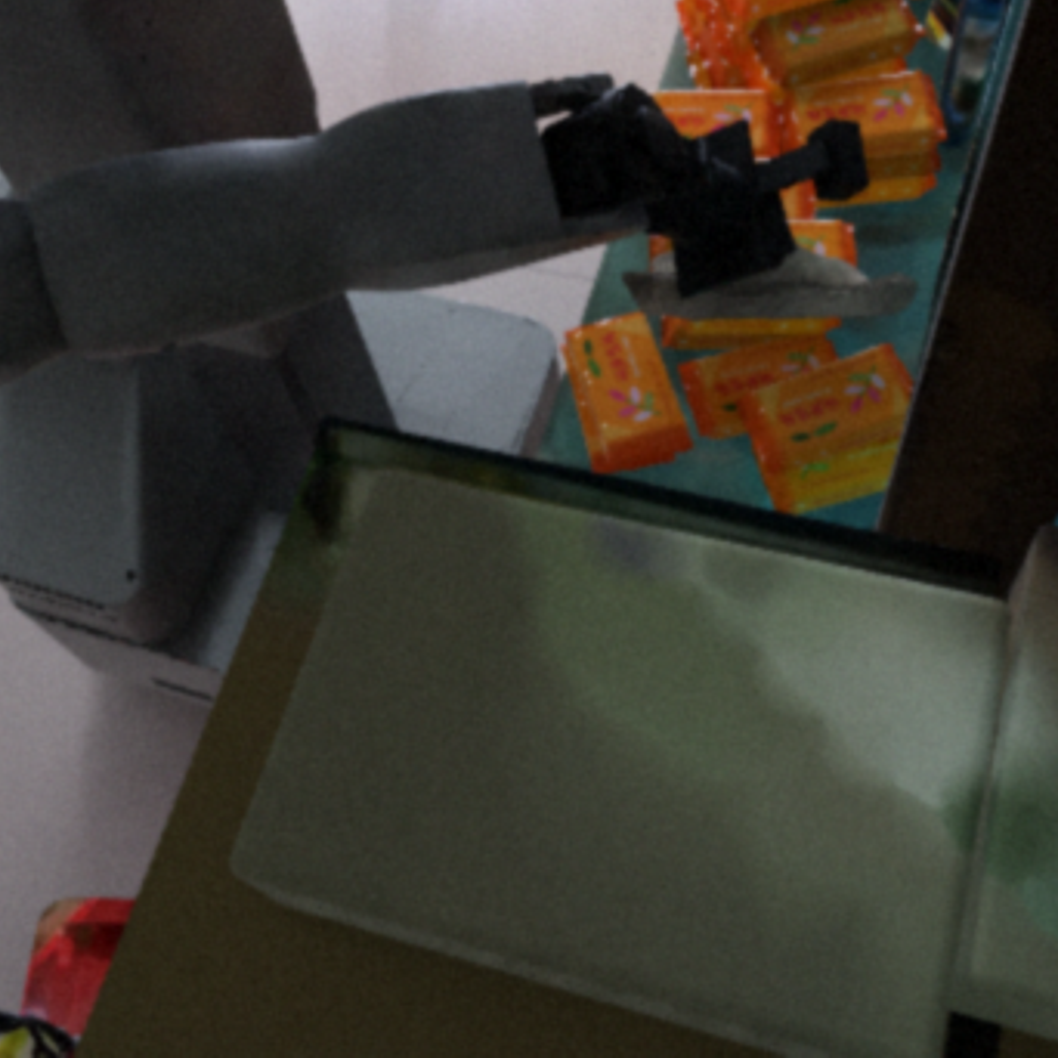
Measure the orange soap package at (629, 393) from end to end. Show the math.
Actual span ≈ 12.1 cm
Edge pixels: (604, 319), (652, 460)
Span in the image = √((652 - 604)² + (460 - 319)²) = 149 px
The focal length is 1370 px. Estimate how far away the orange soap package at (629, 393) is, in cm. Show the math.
Distance from the camera = focal length · actual span / span in the image = 1370 · 12.1 / 149 = 111.3 cm
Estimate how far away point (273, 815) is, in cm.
63.1
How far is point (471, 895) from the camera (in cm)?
60.3
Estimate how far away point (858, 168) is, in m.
0.83
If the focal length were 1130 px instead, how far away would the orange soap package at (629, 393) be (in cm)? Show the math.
Distance from the camera = focal length · actual span / span in the image = 1130 · 12.1 / 149 = 91.8 cm
